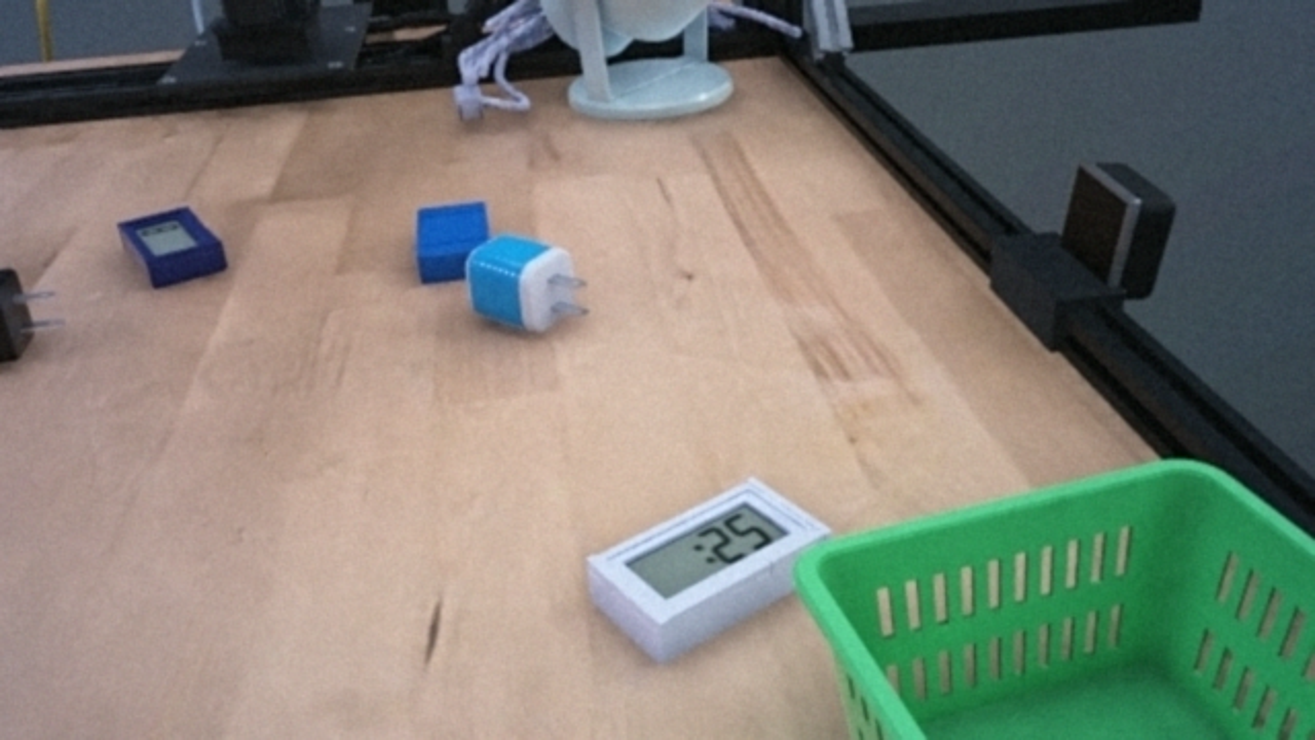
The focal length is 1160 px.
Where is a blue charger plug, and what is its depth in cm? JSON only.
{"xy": [516, 280], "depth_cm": 46.0}
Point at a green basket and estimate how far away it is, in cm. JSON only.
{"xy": [1186, 510], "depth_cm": 27.8}
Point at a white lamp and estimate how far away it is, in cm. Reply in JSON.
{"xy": [697, 91], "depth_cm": 72.5}
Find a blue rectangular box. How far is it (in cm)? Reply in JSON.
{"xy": [448, 225], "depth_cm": 54.6}
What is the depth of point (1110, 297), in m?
0.427
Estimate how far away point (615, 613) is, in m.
0.317
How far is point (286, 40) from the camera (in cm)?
78.3
